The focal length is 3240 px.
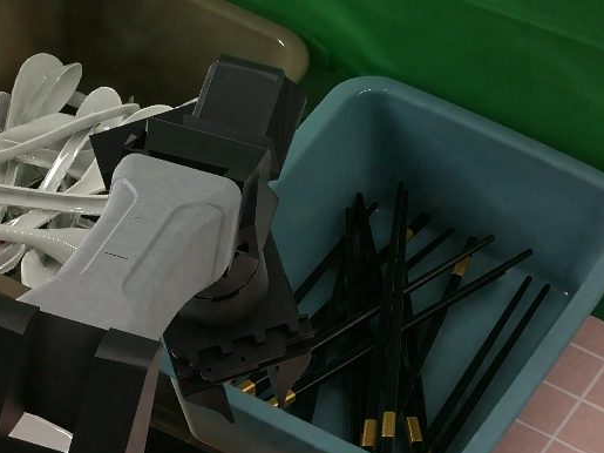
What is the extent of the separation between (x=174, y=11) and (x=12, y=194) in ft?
0.664

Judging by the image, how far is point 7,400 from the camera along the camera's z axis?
4.886 feet

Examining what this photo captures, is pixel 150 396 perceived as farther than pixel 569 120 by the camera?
No

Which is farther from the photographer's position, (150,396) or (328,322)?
(328,322)

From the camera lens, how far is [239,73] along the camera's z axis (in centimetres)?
175.5

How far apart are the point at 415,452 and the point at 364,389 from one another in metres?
0.062

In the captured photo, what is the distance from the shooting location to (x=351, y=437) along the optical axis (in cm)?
204.0

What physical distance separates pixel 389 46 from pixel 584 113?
143 mm

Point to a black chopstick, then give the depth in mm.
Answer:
(391, 377), 2046 mm

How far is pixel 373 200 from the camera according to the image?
7.193 ft

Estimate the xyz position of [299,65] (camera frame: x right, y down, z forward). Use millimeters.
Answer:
(-2, -107, 2157)

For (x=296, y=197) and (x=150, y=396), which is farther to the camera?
(x=296, y=197)

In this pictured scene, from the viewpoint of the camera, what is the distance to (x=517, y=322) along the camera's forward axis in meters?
2.133

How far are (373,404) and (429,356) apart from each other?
0.083m

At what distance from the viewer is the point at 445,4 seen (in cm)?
209.4

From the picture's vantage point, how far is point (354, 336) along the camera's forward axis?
6.857 ft

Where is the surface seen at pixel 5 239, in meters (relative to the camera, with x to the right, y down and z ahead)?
(-0.189, 0.009, 2.059)

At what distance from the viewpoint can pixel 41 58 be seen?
2217 mm
